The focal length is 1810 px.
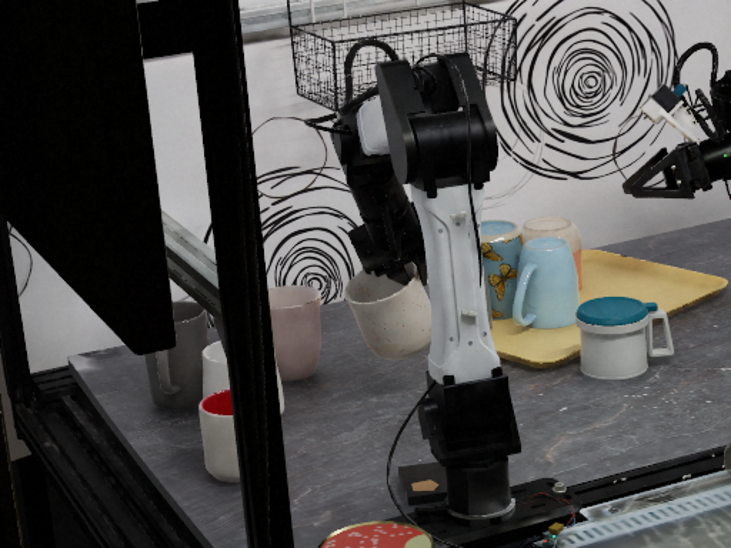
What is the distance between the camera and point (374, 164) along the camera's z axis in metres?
1.988

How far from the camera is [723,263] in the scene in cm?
256.1

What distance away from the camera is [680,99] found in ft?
7.819

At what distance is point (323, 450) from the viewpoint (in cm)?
204.9

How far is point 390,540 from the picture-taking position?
1705 millimetres

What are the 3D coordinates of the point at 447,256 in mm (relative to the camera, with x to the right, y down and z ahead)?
(78, -17, 1729)

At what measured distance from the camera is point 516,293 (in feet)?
7.645

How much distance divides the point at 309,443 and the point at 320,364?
248 mm

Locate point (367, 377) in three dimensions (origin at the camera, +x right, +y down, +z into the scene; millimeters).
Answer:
(3, 129, 2253)

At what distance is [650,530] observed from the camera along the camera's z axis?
1.782 metres

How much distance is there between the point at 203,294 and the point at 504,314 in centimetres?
102.7

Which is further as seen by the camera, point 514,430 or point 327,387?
point 327,387

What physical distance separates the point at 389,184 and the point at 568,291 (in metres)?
0.442

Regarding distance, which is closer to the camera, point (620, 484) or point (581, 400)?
point (620, 484)

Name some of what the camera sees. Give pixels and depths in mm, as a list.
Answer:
- light blue mug (553, 259): 2334 mm

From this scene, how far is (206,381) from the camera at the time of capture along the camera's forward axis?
211.2 cm

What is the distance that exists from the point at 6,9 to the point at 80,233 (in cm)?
16.4

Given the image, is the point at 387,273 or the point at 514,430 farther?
the point at 387,273
